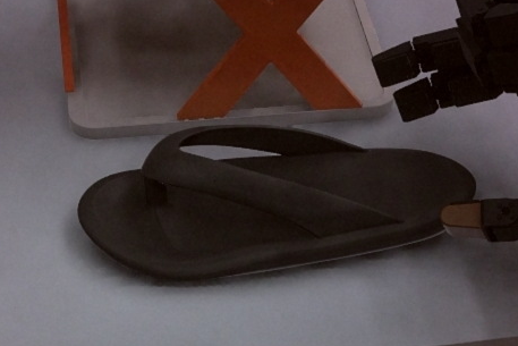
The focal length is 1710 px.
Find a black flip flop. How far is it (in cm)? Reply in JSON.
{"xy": [283, 195], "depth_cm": 119.4}
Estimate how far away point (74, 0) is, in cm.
146.8
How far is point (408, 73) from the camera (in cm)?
128.0
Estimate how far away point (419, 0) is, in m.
1.484
